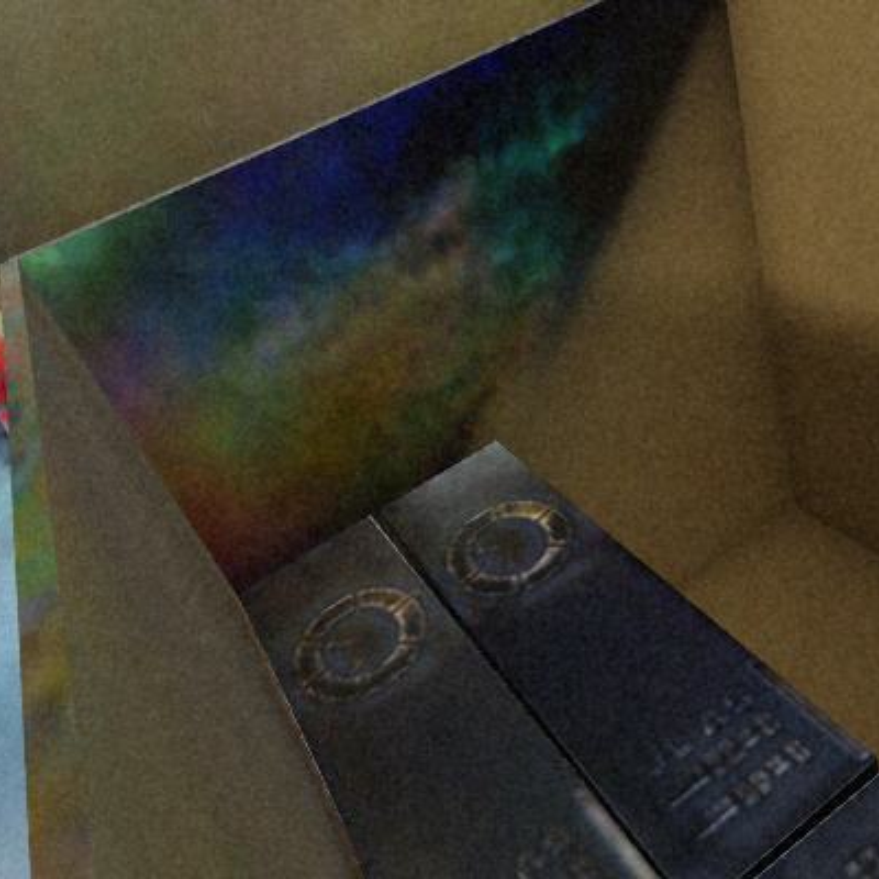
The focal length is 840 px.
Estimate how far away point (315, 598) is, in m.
0.234
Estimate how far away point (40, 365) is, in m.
0.141
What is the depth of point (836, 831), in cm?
14.7
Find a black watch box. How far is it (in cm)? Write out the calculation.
Position in the image: (423, 761)
Edges: (340, 821), (508, 687)
Size in pixels = √((508 - 340)² + (821 - 687)²) = 215 px
True size ≈ 4.4 cm
Depth = focal length × true size / size in pixels = 840 × 4.4 / 215 = 17.2 cm
